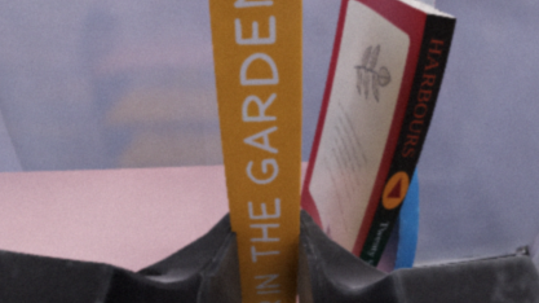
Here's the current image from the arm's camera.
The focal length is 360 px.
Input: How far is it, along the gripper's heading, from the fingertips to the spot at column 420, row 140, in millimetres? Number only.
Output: 23
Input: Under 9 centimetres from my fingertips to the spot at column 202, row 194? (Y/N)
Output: N.
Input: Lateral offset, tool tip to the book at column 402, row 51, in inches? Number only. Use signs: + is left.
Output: -2.2
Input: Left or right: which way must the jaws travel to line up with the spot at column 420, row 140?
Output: right
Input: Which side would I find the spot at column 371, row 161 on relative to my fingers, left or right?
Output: right
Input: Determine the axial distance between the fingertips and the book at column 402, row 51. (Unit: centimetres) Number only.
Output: 4.7
